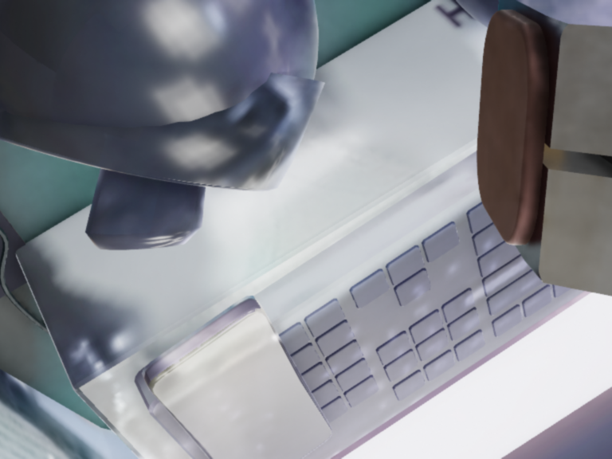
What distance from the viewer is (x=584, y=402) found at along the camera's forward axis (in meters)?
0.53

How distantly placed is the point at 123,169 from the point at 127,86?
2.1cm

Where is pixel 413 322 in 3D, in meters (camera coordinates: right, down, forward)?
(0.053, 0.046, 0.465)

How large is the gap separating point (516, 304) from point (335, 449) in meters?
0.13

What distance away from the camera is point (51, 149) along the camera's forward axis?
0.24 m

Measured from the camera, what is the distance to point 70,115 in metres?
0.24

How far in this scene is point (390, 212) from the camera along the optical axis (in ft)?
1.38

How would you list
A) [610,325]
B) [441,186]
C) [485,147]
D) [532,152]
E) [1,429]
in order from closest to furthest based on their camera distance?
[532,152] < [485,147] < [441,186] < [1,429] < [610,325]

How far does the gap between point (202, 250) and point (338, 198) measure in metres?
0.07

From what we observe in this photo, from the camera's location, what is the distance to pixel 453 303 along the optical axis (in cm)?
46.9

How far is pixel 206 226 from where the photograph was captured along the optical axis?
435 millimetres

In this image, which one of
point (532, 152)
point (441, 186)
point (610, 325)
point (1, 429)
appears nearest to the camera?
point (532, 152)

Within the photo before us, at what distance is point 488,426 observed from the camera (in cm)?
53.9

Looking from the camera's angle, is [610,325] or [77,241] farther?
[610,325]

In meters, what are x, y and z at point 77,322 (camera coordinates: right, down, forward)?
(-0.103, 0.042, 0.422)

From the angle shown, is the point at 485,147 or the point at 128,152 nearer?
the point at 485,147

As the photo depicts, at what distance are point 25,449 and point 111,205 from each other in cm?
26.9

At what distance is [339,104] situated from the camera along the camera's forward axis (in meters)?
0.46

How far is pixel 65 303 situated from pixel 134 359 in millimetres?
48

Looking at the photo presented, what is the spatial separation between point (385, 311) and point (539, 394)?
0.14 meters

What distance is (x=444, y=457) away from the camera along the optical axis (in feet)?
1.76

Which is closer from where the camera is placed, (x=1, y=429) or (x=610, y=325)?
(x=1, y=429)

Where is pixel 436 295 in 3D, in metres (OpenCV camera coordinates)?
(0.063, 0.032, 0.458)
